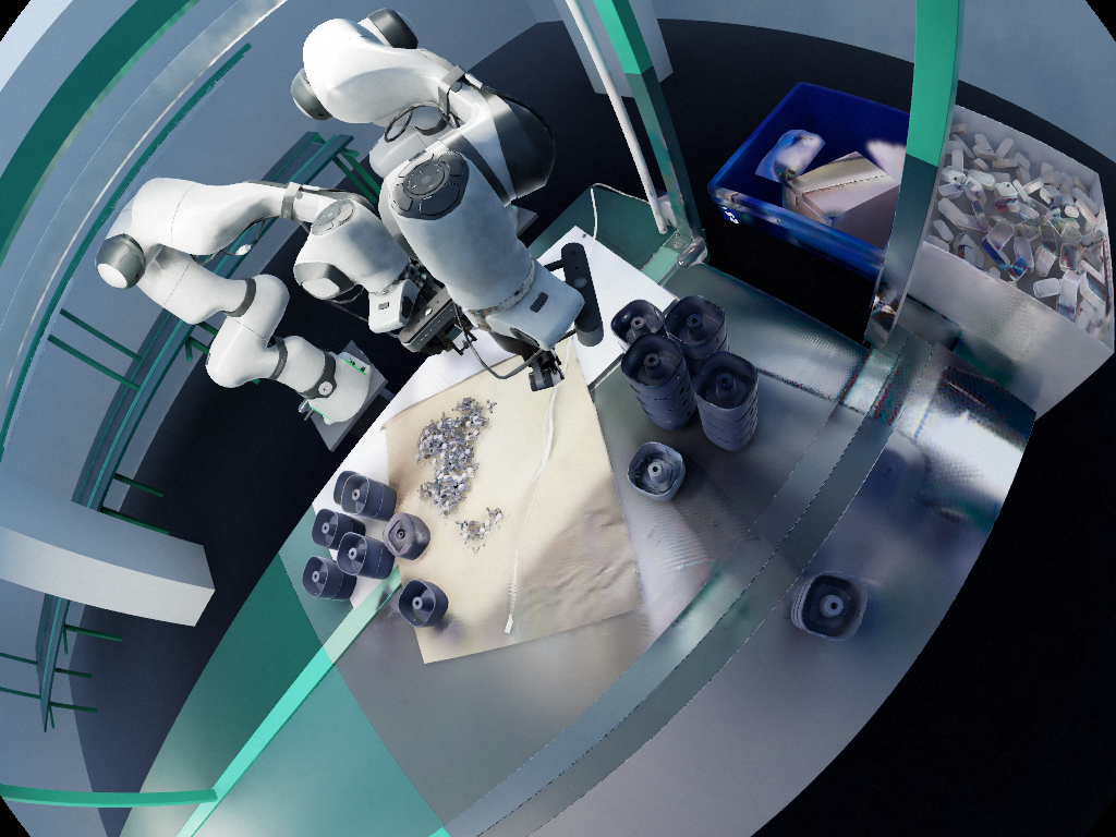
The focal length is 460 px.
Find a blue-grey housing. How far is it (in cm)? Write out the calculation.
Position in the image: (660, 466)
Edges: (632, 458), (681, 483)
Size in pixels = √((681 - 632)² + (483 - 458)²) = 55 px
True size ≈ 8.7 cm
Depth = focal length · true size / size in pixels = 460 · 8.7 / 55 = 72.8 cm
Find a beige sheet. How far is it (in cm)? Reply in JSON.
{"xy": [547, 529], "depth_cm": 78.5}
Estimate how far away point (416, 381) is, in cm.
103.9
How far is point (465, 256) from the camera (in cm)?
35.1
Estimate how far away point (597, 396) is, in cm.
85.3
